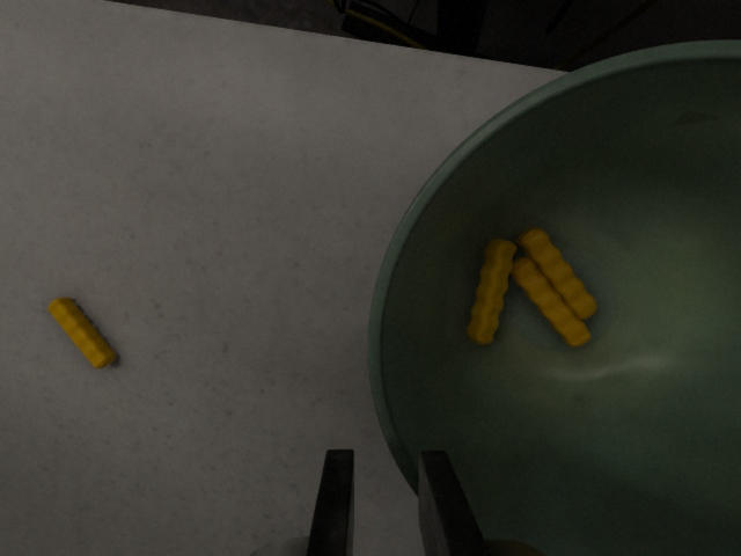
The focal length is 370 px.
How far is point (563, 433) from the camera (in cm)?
17.1
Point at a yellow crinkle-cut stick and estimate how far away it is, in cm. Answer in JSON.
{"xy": [481, 317], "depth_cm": 17.2}
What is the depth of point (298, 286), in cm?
20.8
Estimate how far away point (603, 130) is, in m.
0.123
